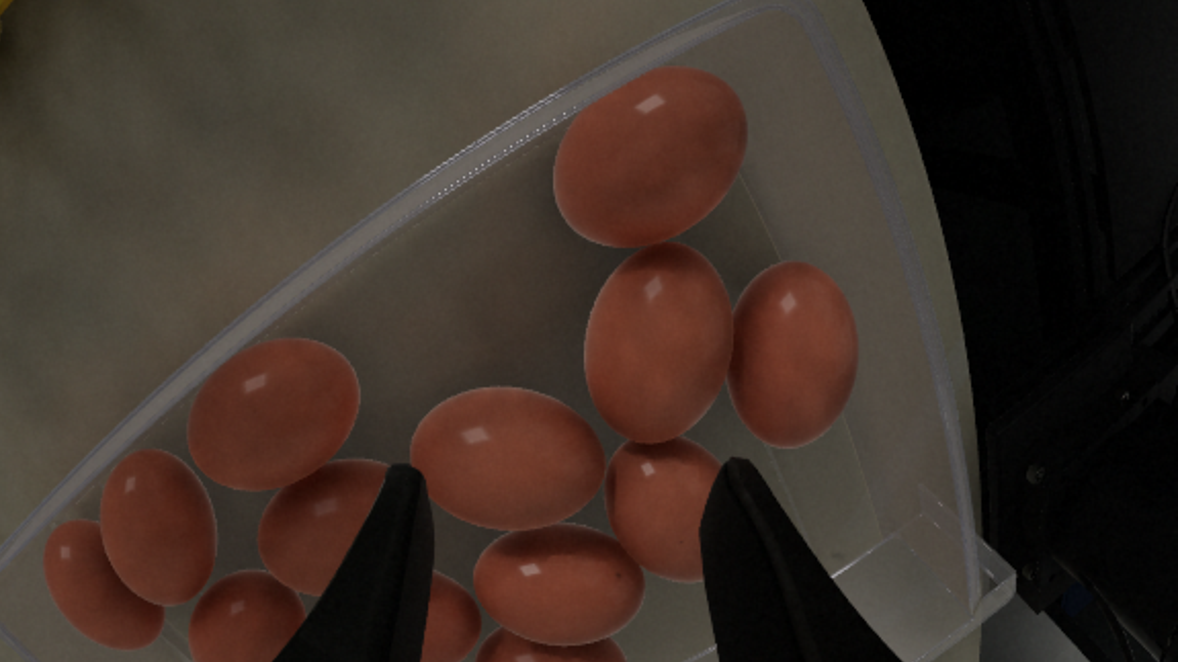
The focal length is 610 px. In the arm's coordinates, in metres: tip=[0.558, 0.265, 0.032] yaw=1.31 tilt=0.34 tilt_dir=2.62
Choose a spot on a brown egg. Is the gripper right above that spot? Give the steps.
Brown egg: pixel (648, 326)
Going straight down, the gripper lands at: (525, 342)
Gap right in the picture ≈ 0.028 m
Gap up in the picture ≈ 0.017 m
Picture right, in the arm's axes = (cos(yaw), sin(yaw)) = (cos(1.31), sin(1.31)) = (0.258, 0.966)
Picture up, in the arm's axes = (-sin(yaw), cos(yaw)) = (-0.966, 0.258)
Move = gap right × picture right + gap up × picture up = 0.028 × (0.258, 0.966) + 0.017 × (-0.966, 0.258) = (-0.009, 0.031) m
Target = tip + move = (0.558, 0.265) + (-0.009, 0.031) = (0.549, 0.296) m
Length of the move = √((-0.009)² + 0.031²) = 0.032 m
Lined up (within 0.02 m)? 0.032 ≥ 0.02, so no
